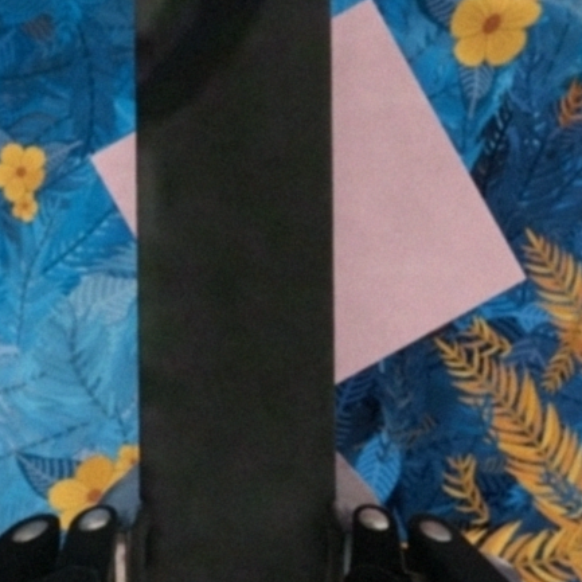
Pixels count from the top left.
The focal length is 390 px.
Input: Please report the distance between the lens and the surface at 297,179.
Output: 3.6 in
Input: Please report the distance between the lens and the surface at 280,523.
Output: 3.9 in
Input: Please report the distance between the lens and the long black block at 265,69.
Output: 3.5 in
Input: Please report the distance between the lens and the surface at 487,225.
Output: 7.1 in
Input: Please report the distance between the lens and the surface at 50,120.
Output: 8.9 in
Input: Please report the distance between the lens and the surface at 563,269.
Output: 10.2 in
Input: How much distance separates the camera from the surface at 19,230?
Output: 9.0 in
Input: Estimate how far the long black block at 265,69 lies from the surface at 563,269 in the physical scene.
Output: 9.8 in
